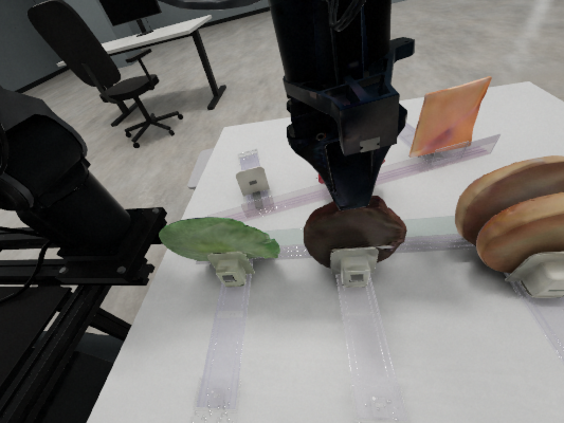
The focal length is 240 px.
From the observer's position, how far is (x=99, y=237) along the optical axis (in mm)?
285

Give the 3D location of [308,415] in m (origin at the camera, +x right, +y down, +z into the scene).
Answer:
(0.019, 0.155, 0.183)

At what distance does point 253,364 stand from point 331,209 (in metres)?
0.153

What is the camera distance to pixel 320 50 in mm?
111

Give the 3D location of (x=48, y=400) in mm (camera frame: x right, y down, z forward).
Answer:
(-430, 346, 410)

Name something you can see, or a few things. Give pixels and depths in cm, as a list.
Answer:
- green lettuce (202, 239): 21.5 cm
- orange cheese slice (435, 130): 32.3 cm
- clear shelf pusher rack (549, 282): 19.5 cm
- dark brown meat patty (326, 222): 20.3 cm
- black cable (41, 260): 33.1 cm

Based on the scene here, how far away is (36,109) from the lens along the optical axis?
223 mm

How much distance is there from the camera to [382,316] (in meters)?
0.223

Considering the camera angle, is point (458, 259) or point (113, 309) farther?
point (113, 309)

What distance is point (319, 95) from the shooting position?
103mm

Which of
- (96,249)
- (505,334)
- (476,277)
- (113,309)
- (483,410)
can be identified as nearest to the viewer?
(483,410)

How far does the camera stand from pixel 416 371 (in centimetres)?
19.3

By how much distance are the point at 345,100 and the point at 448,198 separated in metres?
0.269

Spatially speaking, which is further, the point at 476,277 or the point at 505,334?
the point at 476,277

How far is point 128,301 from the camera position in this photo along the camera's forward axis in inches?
44.37

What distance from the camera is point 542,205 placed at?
173 mm

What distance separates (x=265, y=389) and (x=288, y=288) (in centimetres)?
9.0

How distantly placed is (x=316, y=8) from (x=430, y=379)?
25.0 centimetres
